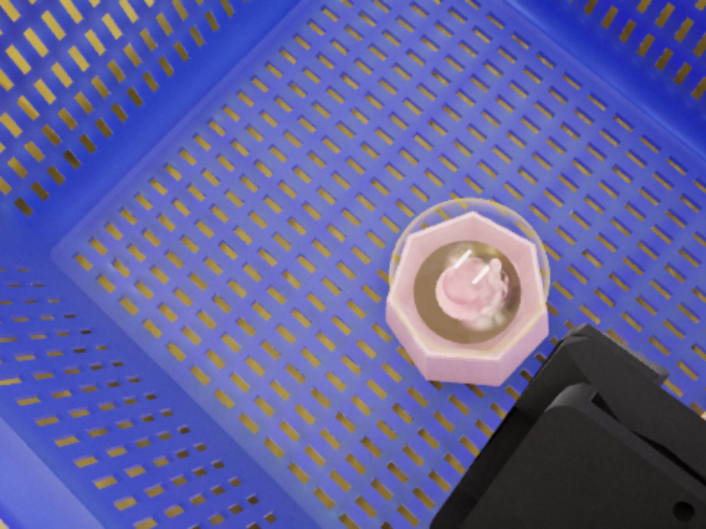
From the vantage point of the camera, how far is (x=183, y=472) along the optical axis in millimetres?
323

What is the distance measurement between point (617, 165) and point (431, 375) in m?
0.091

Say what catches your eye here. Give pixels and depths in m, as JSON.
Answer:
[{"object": "pink snow globe", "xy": [468, 321], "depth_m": 0.318}]

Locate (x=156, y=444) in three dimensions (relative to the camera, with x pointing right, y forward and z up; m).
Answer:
(-0.053, 0.326, -0.048)

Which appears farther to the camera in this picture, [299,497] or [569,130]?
[569,130]

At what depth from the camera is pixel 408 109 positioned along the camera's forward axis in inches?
15.59

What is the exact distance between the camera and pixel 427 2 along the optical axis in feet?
1.333

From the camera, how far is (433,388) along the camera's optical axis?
1.214 feet

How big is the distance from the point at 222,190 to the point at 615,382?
179mm

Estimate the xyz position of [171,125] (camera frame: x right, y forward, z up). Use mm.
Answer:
(-60, 398, 46)

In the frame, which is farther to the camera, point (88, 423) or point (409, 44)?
point (409, 44)

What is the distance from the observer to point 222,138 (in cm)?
39.7

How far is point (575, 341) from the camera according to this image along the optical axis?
9.90 inches

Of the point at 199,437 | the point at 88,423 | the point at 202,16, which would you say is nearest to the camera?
the point at 88,423

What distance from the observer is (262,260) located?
0.385 meters

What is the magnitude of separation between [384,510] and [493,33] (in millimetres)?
159

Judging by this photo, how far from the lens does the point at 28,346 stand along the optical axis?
32.1 centimetres

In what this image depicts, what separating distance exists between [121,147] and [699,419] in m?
0.212
